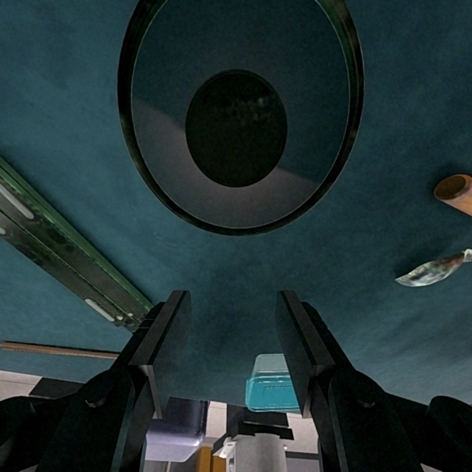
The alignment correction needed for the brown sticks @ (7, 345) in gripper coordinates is 0.355 meters to the left and 0.186 meters down.
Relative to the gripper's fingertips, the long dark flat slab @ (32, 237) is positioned 0.200 meters to the left, 0.006 meters up and 0.099 meters forward.
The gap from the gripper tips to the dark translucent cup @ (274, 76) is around 0.145 meters.
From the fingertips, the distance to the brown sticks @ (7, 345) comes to 0.427 meters.
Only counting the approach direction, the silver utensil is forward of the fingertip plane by 0.094 meters.
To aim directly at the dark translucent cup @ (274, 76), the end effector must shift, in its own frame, up.
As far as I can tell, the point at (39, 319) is 0.255 meters from the camera.
